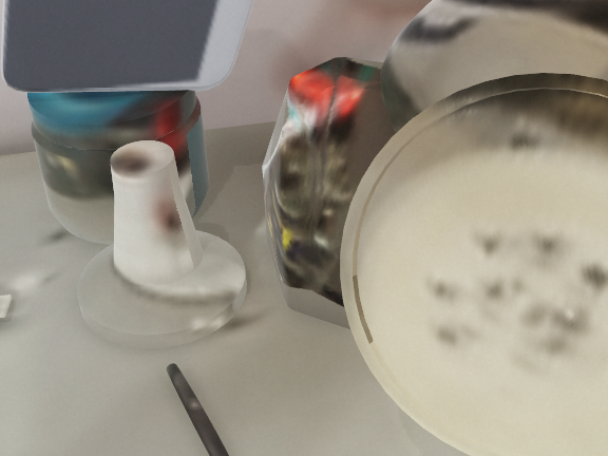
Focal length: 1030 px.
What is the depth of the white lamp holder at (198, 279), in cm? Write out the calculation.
Real size ~ 7.7 cm
Edges: (114, 236), (245, 271)
Size in the image = sqrt((245 - 114)**2 + (271 - 236)**2) = 136 px
Depth = focal length * real size / size in the image = 1030 * 7.7 / 136 = 58.3 cm
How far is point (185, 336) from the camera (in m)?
0.539
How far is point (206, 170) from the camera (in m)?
0.633
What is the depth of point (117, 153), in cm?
52.8
